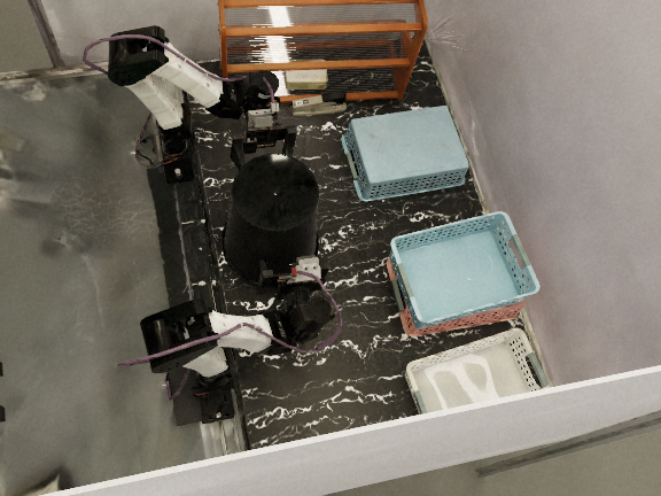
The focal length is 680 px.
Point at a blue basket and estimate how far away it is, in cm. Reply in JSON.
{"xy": [375, 142], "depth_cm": 172.6}
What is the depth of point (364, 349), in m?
1.593
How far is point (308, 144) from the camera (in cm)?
180.6
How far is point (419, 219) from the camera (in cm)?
174.4
